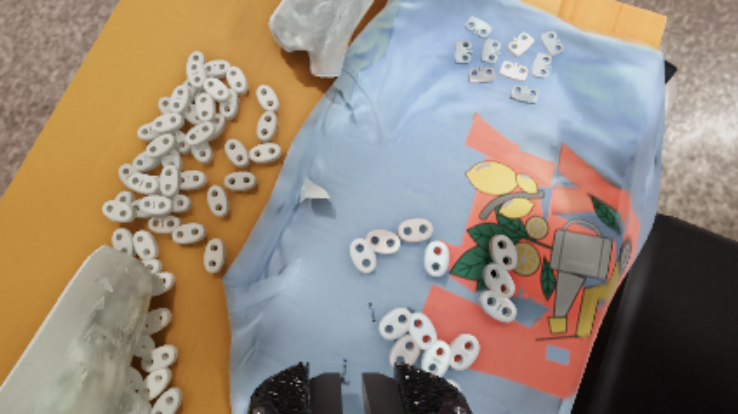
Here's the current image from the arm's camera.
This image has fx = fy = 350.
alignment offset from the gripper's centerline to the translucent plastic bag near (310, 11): 2.4 centimetres to the left and 21.9 centimetres up
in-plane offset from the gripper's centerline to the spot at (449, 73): 7.5 centimetres to the right and 18.7 centimetres up
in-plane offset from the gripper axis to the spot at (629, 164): 18.7 centimetres to the right and 12.0 centimetres up
